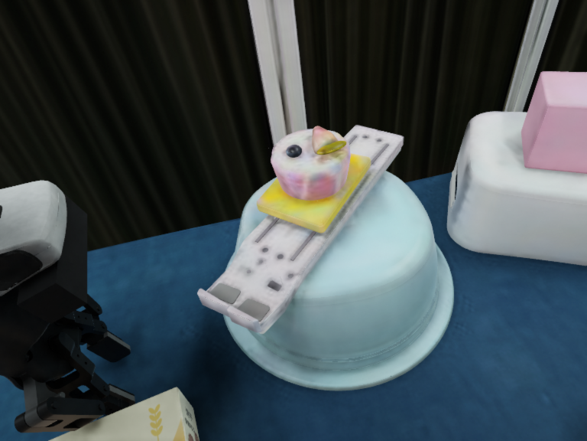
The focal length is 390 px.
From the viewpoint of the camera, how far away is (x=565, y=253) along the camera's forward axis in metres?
0.410

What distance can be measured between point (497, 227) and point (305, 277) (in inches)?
9.08

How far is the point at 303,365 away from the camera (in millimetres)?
366

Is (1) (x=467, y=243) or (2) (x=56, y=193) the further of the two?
(1) (x=467, y=243)

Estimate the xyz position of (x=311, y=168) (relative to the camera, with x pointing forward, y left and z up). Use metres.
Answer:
(0.322, -0.015, 0.043)

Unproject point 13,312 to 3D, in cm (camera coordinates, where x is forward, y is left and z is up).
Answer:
(24.7, 17.8, -5.9)

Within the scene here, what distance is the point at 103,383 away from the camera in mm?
321

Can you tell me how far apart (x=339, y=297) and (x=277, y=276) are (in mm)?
53

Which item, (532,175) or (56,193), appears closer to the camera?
(56,193)

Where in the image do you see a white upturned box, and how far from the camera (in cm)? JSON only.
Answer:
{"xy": [502, 199], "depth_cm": 38.9}

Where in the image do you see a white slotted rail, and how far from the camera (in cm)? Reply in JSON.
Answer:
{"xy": [293, 256], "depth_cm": 31.9}

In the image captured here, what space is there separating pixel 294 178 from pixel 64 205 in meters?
0.169

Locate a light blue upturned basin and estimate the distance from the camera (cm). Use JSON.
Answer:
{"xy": [390, 273], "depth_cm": 31.8}

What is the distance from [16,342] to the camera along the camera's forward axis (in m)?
0.252

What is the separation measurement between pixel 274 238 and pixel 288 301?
61mm

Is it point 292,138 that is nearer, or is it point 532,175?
point 292,138

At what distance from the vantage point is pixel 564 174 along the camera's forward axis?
1.256ft

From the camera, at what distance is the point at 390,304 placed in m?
0.325

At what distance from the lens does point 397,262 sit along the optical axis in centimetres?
32.4

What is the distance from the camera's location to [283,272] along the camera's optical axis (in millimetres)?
309

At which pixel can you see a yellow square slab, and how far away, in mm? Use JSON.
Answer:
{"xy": [303, 212], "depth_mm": 337}
